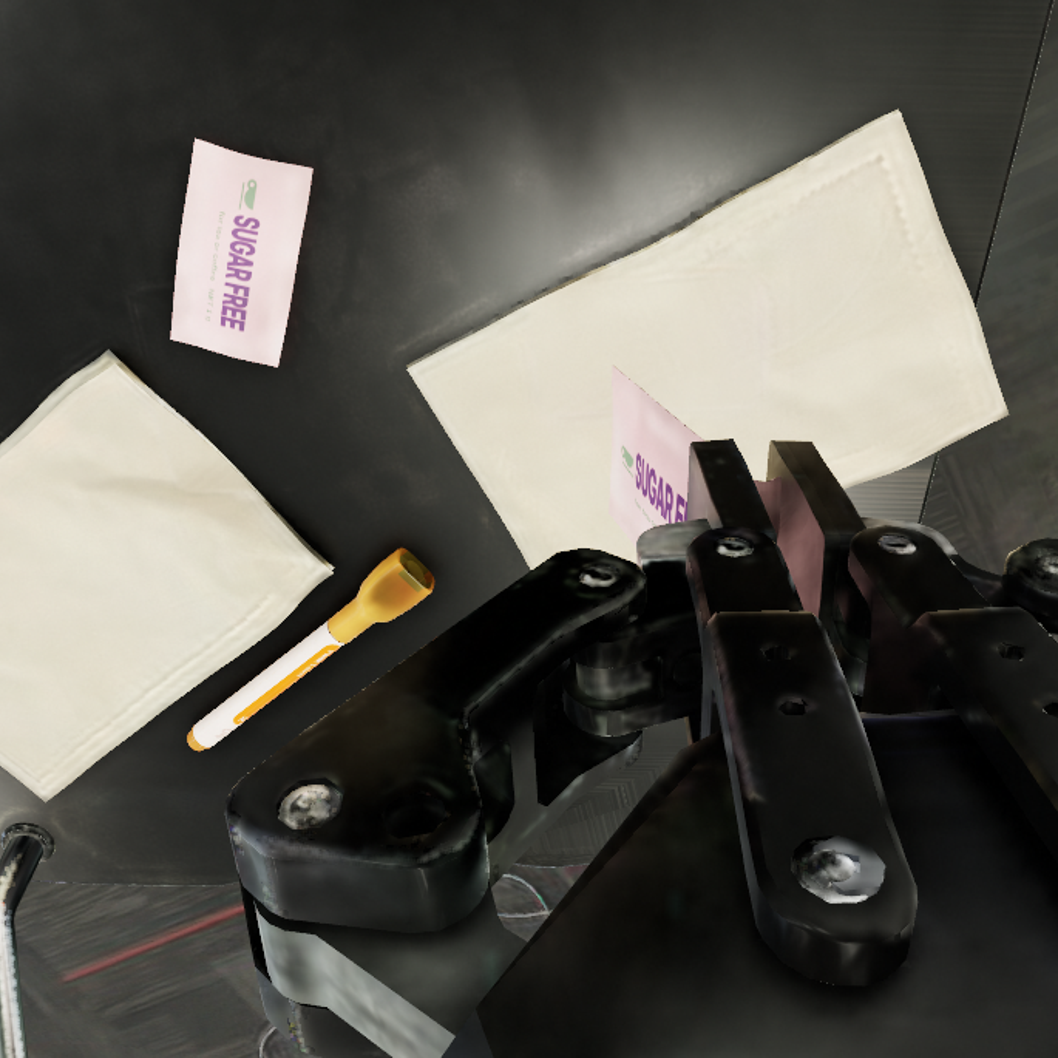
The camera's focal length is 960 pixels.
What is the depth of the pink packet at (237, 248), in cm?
29.4
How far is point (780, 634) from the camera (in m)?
0.099
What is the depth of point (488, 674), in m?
0.102
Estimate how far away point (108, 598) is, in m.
0.342
